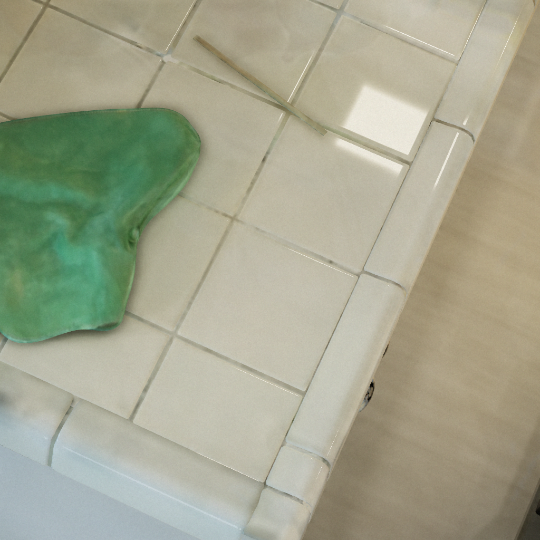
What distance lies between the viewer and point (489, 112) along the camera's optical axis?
127.0cm

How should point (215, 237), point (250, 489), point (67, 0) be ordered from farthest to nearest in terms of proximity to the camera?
1. point (67, 0)
2. point (215, 237)
3. point (250, 489)

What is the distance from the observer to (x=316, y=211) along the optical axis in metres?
1.196

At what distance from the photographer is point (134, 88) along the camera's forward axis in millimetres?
1222

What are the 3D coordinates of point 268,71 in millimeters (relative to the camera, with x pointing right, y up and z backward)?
(-1, 167, -1245)

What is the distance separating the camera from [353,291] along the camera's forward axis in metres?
1.170

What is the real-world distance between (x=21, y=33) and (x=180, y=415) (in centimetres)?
35.7

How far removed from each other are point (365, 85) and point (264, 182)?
131 mm

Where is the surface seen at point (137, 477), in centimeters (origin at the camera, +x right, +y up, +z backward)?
(-9.7, -15.3, -108.7)

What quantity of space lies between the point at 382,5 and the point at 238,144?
0.193 metres

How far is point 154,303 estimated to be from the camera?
1.145 meters

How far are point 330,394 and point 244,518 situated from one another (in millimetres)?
118

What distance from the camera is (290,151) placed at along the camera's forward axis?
1216mm

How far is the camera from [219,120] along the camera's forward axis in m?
1.220

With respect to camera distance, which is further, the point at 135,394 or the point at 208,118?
the point at 208,118

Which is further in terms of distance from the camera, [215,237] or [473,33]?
[473,33]

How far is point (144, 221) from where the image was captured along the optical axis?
3.812ft

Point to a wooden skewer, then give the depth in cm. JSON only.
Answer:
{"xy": [307, 118], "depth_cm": 122.8}
